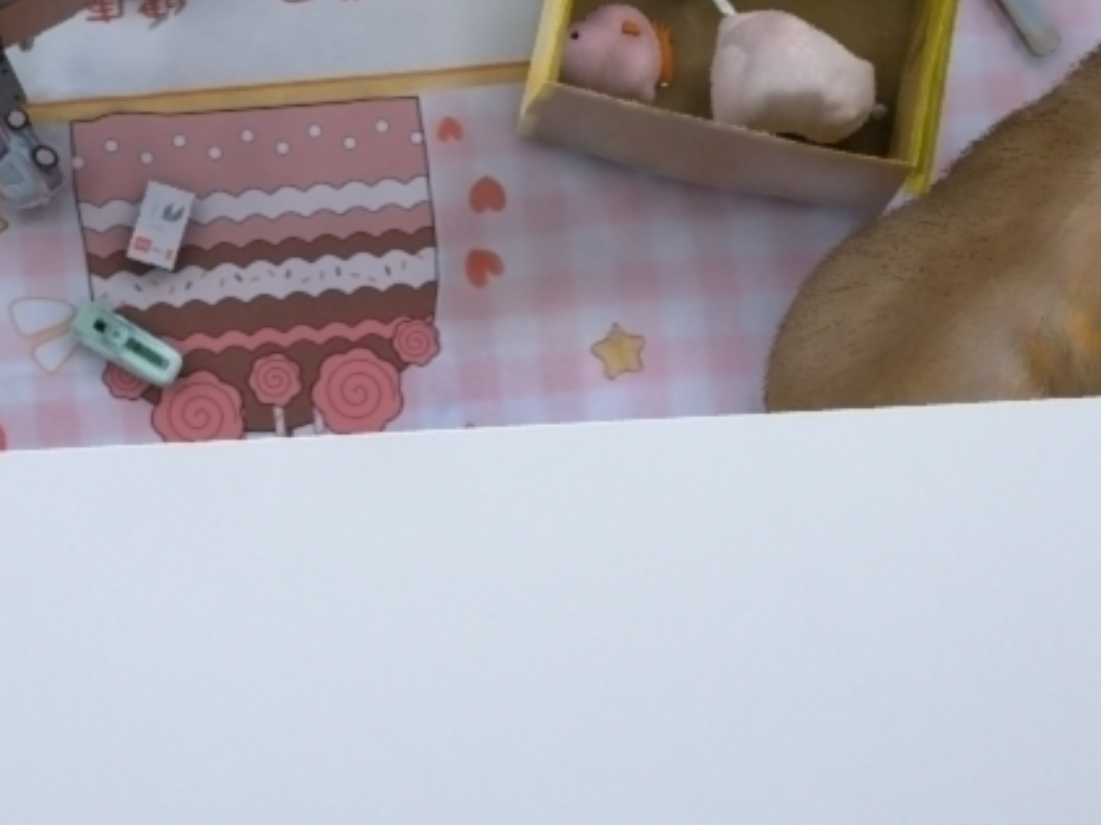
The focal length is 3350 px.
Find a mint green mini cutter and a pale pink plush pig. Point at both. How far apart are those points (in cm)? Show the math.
Mint green mini cutter: pixel (121, 339), depth ≈ 200.3 cm
Pale pink plush pig: pixel (782, 71), depth ≈ 203.7 cm
Difference in the image plane ≈ 42.9 cm
Depth difference = 203.7 - 200.3 = 3.4 cm
Distance = √(difference in the image plane² + depth difference²) = √(42.9² + 3.4²) = 43.0 cm
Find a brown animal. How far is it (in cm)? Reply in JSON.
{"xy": [1050, 204], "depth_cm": 201.3}
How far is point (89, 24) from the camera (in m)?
2.064
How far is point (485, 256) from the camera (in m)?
2.066
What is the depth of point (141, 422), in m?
2.012
